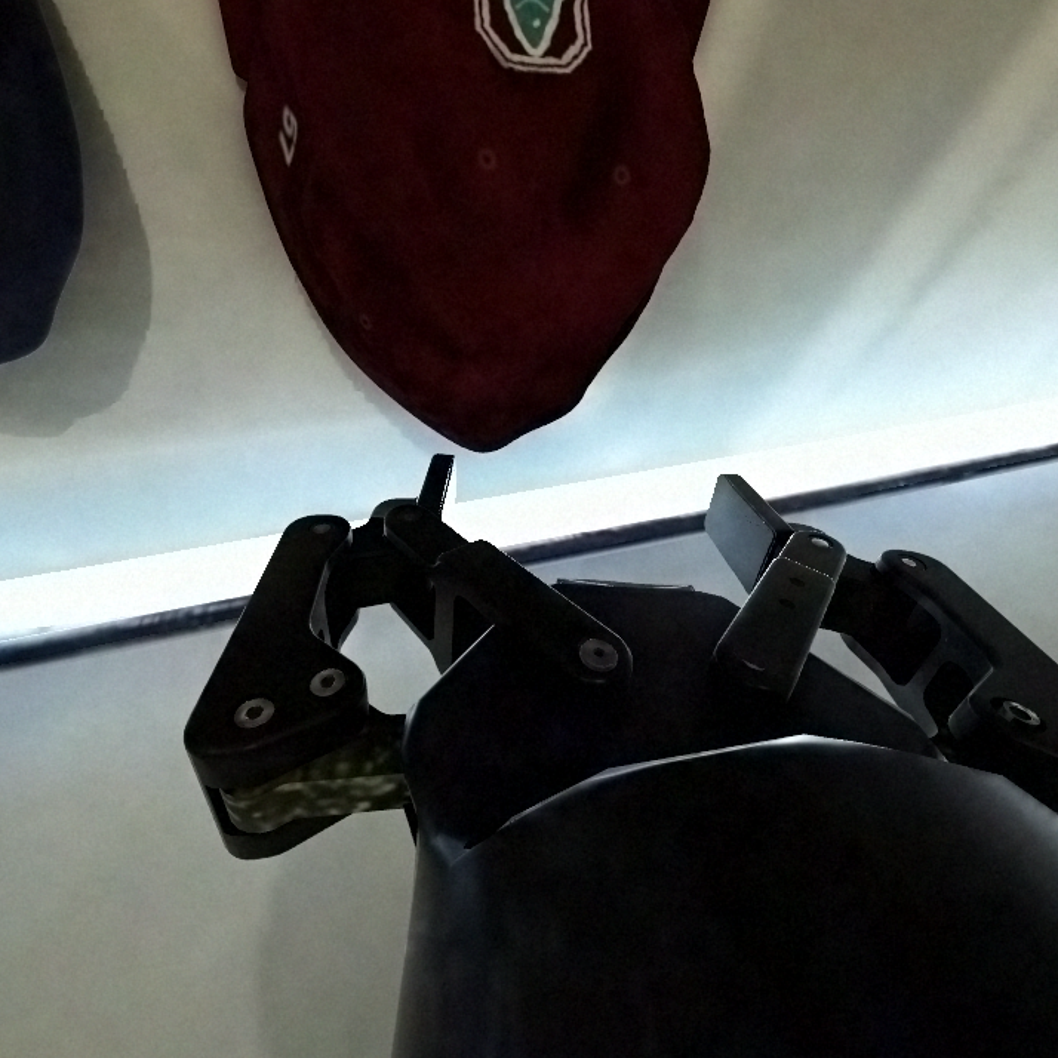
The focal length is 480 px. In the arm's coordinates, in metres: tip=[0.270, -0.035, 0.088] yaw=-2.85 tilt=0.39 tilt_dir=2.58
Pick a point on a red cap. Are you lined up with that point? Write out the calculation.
Red cap: at (531, 31)
Going straight down, the gripper lands at: (537, 392)
Offset right in the picture ≈ -0.006 m
Offset up in the picture ≈ 0.112 m
Picture right, in the arm's axes = (cos(yaw), sin(yaw)) = (cos(-2.85), sin(-2.85)) = (-0.958, -0.287)
Picture up, in the arm's axes = (-sin(yaw), cos(yaw)) = (0.287, -0.958)
Move = offset right · picture right + offset up · picture up = -0.006 · (-0.958, -0.287) + 0.112 · (0.287, -0.958) = (0.038, -0.106) m
Goal = tip + move = (0.270, -0.035) + (0.038, -0.106) = (0.308, -0.141) m
Distance to move = √(0.038² + (-0.106)²) = 0.113 m
Lined up (within 0.02 m)? 0.113 ≥ 0.02, so no
